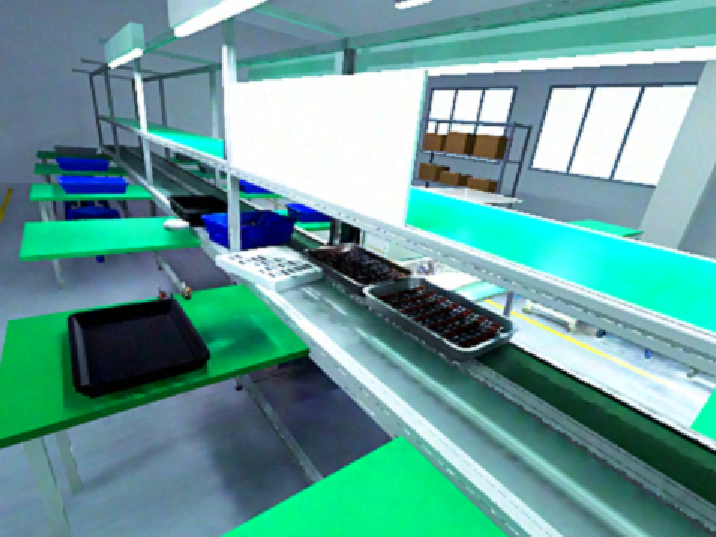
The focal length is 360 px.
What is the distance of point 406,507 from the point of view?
668mm

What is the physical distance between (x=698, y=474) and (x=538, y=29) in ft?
4.222

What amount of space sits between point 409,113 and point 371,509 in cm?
77.3

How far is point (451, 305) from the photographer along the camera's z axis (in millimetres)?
1376

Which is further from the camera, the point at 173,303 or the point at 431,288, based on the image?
the point at 431,288

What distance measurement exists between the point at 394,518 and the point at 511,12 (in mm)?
1365

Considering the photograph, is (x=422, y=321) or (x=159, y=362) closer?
(x=159, y=362)

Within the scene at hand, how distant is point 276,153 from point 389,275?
71.3 centimetres

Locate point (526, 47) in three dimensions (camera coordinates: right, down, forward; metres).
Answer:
(0.547, -0.714, 1.207)

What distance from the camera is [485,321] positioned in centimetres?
128.7

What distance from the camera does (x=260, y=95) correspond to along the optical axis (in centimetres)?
127.0

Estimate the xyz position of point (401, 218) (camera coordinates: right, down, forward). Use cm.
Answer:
(9.7, -10.9, 80.3)

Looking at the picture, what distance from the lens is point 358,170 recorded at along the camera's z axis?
2.963 ft

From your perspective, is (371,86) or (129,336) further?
(129,336)

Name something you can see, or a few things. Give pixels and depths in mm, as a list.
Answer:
- steel tray (445, 344): 1090 mm

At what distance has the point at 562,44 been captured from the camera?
44.14 inches

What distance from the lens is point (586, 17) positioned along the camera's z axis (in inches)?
41.91

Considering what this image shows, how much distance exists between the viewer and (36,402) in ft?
2.729
